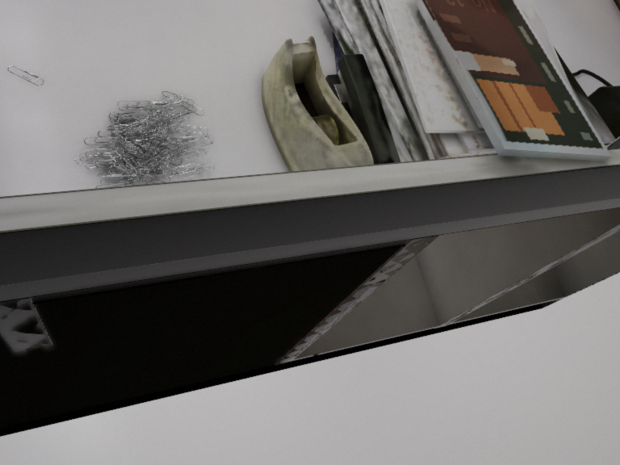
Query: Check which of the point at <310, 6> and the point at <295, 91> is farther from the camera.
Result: The point at <310, 6> lies farther out.
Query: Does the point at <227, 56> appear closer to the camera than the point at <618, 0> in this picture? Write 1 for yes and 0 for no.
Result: 1
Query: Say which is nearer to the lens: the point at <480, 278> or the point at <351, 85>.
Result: Should be the point at <351, 85>.
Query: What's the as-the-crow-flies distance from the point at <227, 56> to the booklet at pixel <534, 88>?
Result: About 333 mm apart.
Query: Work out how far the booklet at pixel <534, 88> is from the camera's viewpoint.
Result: 586 mm, roughly.
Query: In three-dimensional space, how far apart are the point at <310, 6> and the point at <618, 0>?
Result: It comes to 544 mm.
